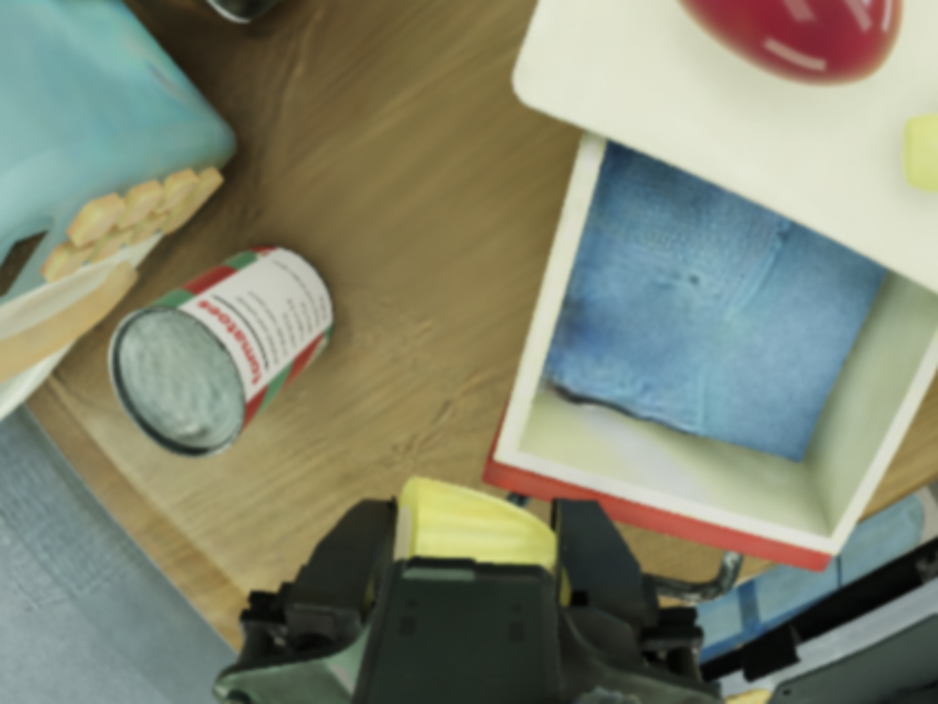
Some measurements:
In this picture, the open drawer at pixel [751, 497] is left of the gripper or right?
right

how far away is the open drawer at pixel [751, 497] from the camera in this shot
Use cm.
20.8 centimeters

